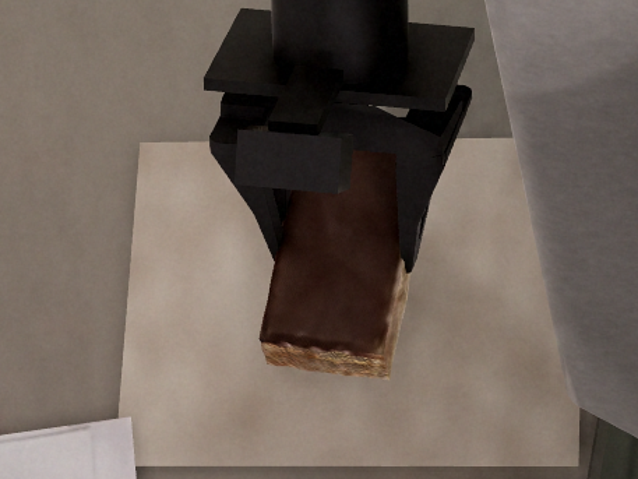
- point (566, 62) compared to point (251, 277), nearer: point (566, 62)
- point (475, 279) camera distance: 5 ft
- 3D dist point (566, 62) to point (251, 277): 2 ft
- range to point (28, 349): 5 ft
- camera range to point (35, 437): 5 ft
- point (83, 87) depth: 5 ft
- point (105, 383) distance from lens: 5 ft
